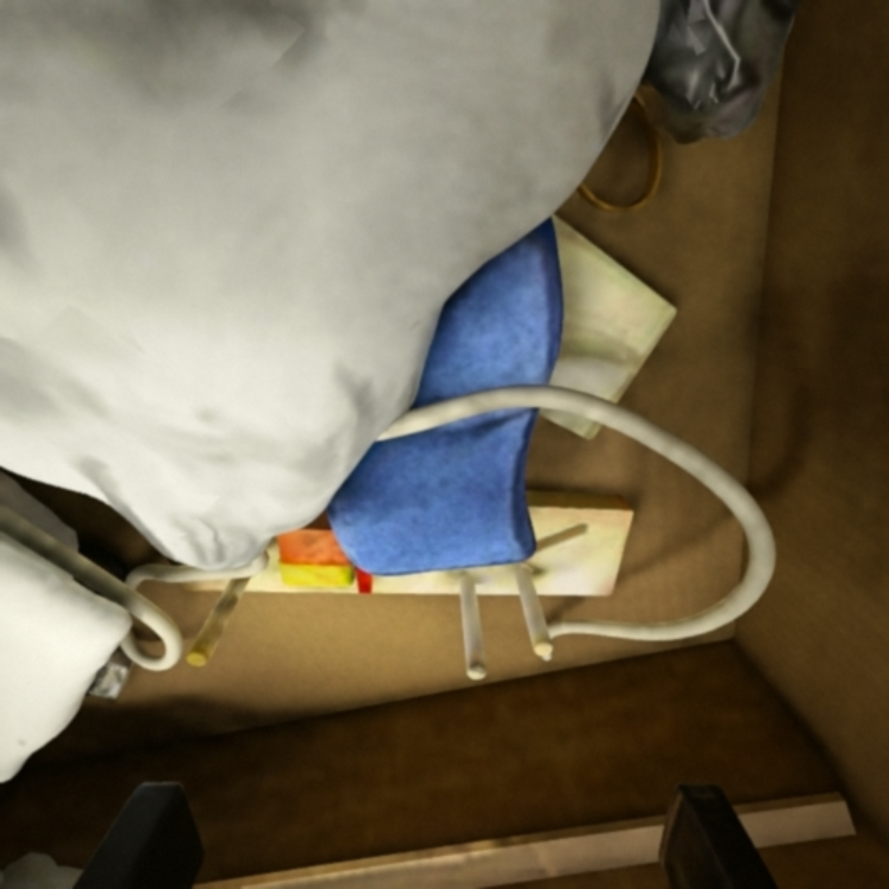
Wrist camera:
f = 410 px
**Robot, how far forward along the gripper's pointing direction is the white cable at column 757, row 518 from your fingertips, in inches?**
Close to 1.5in.

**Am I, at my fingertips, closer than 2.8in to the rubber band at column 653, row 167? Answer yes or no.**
No

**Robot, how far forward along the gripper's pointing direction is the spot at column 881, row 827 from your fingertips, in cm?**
Approx. 3.9cm.

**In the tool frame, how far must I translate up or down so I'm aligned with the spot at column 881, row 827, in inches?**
Go 4.1in down.

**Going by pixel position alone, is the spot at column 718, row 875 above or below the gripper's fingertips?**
The spot at column 718, row 875 appears below the gripper's fingertips in the photo.

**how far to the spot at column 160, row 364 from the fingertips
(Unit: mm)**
Close to 93mm.

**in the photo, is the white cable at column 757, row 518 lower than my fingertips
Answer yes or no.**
No.

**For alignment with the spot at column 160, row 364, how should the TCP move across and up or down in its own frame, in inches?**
Move 2.0in to the left and 3.0in up.

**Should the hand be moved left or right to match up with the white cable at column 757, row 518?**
Right!

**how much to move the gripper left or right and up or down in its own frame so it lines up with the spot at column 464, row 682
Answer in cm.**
Move 1.5cm to the right and 12.8cm down.

